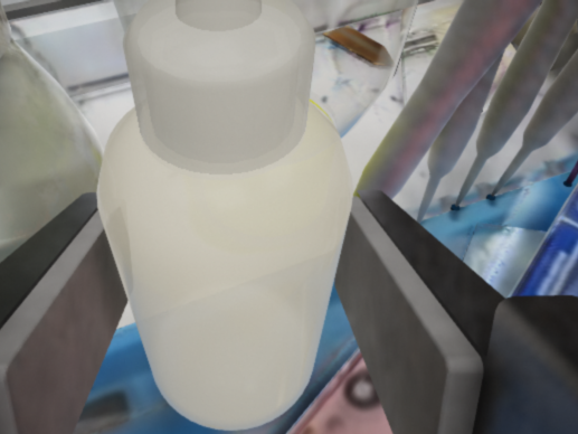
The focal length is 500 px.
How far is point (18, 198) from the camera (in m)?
0.119
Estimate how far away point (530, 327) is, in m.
0.036
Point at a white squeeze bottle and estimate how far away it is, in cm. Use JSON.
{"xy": [221, 351], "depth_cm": 7.4}
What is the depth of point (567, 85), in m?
0.125
